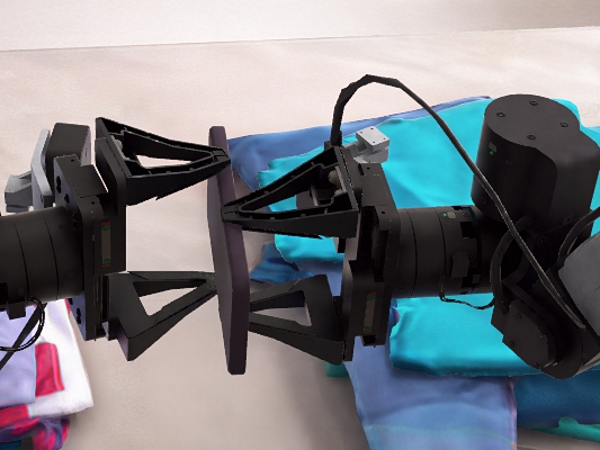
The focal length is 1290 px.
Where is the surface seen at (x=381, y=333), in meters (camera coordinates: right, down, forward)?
(0.051, 0.068, 0.809)

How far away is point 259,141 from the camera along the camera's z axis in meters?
1.162

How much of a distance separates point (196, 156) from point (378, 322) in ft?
0.499

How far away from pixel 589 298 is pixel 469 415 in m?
0.197

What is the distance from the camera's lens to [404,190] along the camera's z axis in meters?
1.072

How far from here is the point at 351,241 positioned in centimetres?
80.1

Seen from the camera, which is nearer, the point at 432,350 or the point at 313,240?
the point at 432,350

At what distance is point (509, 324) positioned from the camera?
76.7cm

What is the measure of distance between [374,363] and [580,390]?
154 millimetres

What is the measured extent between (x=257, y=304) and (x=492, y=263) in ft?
0.518

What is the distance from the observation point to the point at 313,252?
100.9 cm

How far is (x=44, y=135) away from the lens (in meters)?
0.840

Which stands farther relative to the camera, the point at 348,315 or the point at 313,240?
the point at 313,240

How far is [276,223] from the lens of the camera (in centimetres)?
75.8

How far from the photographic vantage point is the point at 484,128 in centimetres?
76.2

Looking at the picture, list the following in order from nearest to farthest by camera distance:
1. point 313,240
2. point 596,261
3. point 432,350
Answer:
point 596,261
point 432,350
point 313,240

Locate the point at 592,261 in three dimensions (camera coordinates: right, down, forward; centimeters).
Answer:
(16.2, 2.0, 71.8)
